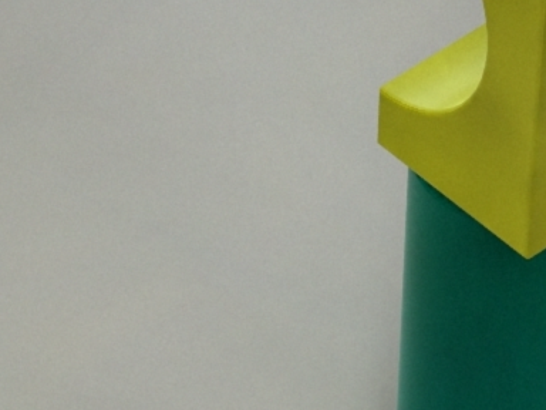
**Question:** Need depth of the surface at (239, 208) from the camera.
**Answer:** Around 60 centimeters.

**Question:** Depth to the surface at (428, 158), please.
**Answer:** Around 52 centimeters.

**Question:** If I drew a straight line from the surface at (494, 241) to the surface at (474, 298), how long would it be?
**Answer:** 1 centimeter or so.

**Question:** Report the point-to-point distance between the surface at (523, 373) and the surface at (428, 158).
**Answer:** Somewhere around 4 centimeters.

